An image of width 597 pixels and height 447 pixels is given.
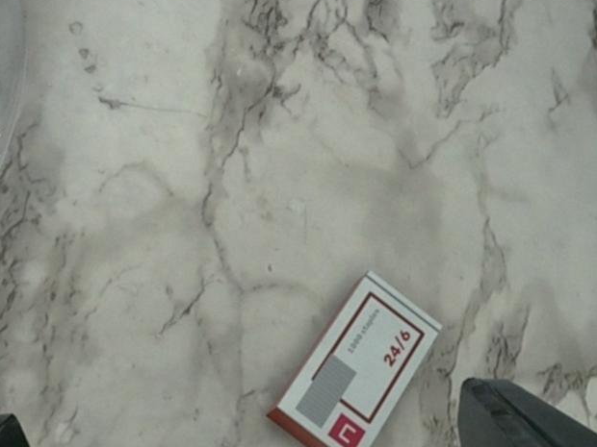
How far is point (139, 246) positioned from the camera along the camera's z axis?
1.277 feet

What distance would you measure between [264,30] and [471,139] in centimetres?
10.5

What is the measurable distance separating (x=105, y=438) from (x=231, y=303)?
7.1 centimetres

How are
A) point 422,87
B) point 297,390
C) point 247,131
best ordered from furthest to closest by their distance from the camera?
point 422,87, point 247,131, point 297,390

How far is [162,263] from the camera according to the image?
390 millimetres

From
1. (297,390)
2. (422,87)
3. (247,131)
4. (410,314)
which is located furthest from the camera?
(422,87)

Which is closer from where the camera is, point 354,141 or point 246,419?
point 246,419

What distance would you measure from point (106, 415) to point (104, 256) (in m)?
0.060

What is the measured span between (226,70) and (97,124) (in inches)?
2.47

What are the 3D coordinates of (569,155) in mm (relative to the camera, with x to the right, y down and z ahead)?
(126, -32, 480)

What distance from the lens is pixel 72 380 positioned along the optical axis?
0.361 m

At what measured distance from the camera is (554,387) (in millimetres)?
427

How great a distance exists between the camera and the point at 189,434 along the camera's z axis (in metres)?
0.367

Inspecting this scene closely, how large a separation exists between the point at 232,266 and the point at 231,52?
98 millimetres

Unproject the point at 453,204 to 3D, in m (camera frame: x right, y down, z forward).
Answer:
(0.067, -0.008, 0.447)

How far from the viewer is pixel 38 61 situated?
0.406 metres

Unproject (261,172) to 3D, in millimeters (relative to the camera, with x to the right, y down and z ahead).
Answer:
(-15, -21, 420)

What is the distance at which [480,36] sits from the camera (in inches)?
19.34

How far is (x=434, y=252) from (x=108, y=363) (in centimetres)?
14.7

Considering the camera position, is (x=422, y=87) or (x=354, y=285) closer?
(x=354, y=285)

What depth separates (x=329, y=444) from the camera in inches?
14.46

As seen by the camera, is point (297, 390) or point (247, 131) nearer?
point (297, 390)

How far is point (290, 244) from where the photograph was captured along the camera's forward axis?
0.411 meters
